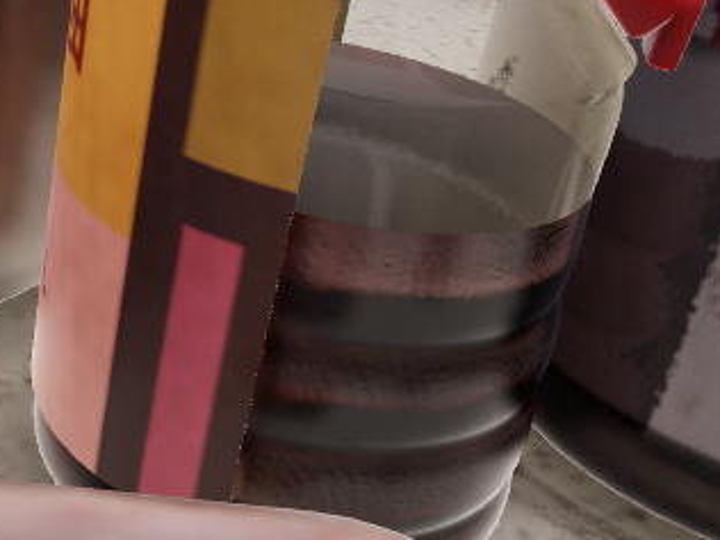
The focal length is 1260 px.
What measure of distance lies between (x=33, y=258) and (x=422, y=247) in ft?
0.47

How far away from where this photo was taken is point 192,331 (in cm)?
21.9

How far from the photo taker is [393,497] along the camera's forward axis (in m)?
0.24

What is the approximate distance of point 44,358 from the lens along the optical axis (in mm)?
253

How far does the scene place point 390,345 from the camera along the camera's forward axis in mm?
224

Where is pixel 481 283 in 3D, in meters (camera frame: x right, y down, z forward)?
(0.021, 0.003, 0.225)

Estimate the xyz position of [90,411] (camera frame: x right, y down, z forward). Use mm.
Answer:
(-52, 27, 239)

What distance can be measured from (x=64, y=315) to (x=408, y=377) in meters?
0.07

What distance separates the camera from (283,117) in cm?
19.9

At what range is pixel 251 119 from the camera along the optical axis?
0.20 meters

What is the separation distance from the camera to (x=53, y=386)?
0.25m

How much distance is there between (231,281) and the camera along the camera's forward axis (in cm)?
21.3

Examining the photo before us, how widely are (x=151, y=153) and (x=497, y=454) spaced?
93 mm

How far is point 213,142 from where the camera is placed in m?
0.20

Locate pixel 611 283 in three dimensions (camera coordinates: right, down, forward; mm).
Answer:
(53, 3, 279)
